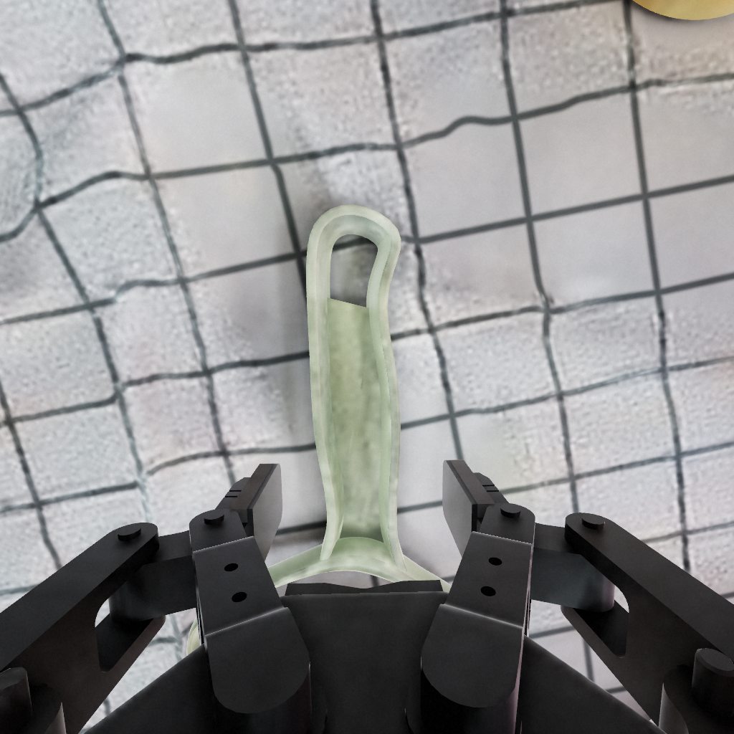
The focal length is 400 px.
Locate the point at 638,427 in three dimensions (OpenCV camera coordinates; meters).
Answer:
(0.118, 0.026, 0.175)

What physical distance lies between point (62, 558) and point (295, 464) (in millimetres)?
112

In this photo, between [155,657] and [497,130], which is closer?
[497,130]

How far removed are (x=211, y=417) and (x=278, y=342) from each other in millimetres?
43

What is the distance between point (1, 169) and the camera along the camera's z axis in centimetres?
15.4

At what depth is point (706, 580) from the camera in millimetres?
186

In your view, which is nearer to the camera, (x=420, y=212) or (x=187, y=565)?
(x=187, y=565)

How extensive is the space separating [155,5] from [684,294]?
0.768 ft

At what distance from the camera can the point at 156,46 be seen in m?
0.150

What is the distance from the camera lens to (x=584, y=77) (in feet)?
0.507

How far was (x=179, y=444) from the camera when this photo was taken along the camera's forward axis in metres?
0.171

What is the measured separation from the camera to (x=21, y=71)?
0.485ft

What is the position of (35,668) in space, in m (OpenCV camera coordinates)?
(-0.054, 0.049, 0.066)

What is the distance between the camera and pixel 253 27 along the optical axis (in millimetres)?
150

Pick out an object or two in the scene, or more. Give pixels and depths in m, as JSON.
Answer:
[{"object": "lint roller", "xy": [370, 404], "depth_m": 0.165}]

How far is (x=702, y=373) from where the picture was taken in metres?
0.172

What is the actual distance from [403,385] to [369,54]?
5.04 inches

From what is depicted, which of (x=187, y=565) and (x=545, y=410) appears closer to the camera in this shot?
(x=187, y=565)
